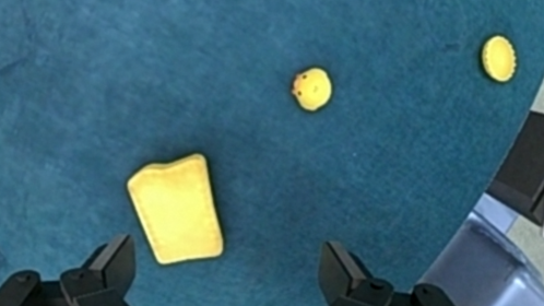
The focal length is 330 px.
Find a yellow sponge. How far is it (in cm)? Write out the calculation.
Location: (168, 215)
Edge pixels: (164, 162), (185, 259)
Size in the image = √((185 - 164)² + (259 - 162)²) = 99 px
Actual size ≈ 9.7 cm
Depth = focal length · actual size / size in the image = 330 · 9.7 / 99 = 32.3 cm
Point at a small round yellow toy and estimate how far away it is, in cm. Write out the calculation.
Location: (310, 92)
Edge pixels: (302, 74), (324, 103)
Size in the image = √((324 - 302)² + (103 - 74)²) = 36 px
Actual size ≈ 3.1 cm
Depth = focal length · actual size / size in the image = 330 · 3.1 / 36 = 28.4 cm
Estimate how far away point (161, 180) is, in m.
0.30
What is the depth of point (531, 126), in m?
0.37
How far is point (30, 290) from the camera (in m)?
0.09
